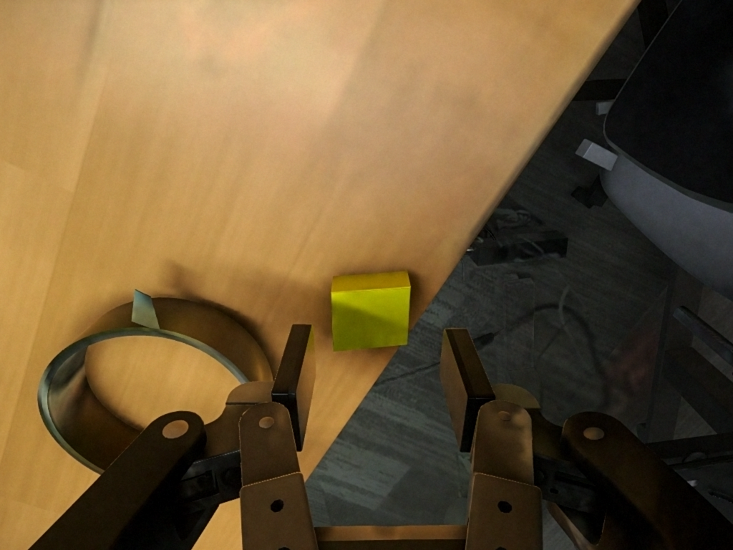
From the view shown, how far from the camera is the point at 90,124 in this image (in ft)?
0.494

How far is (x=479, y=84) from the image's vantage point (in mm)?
147

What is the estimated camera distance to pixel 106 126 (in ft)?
0.495

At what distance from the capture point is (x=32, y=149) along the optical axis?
154 millimetres

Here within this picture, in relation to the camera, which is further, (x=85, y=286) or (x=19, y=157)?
(x=85, y=286)

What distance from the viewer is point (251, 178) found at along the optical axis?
0.523 feet

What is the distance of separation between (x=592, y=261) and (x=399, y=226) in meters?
1.123

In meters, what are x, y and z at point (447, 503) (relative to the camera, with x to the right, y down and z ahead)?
(0.280, 0.787, 1.534)

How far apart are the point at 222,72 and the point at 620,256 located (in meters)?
1.208

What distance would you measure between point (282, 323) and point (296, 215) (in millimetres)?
48

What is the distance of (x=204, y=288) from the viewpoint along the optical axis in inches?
7.03

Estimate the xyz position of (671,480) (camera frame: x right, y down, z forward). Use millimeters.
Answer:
(62, 42, 90)

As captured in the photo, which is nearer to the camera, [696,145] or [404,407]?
[696,145]

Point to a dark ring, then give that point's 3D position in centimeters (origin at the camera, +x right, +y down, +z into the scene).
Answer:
(225, 337), at (-5.4, 2.4, 17.1)

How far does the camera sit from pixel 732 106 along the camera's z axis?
34.5cm

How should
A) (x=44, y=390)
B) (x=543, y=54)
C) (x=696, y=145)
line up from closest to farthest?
(x=543, y=54) → (x=44, y=390) → (x=696, y=145)

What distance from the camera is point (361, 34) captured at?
0.459 feet

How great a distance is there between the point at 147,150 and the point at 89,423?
12.1 centimetres

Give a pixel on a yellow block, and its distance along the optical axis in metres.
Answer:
[376, 302], 0.165 metres
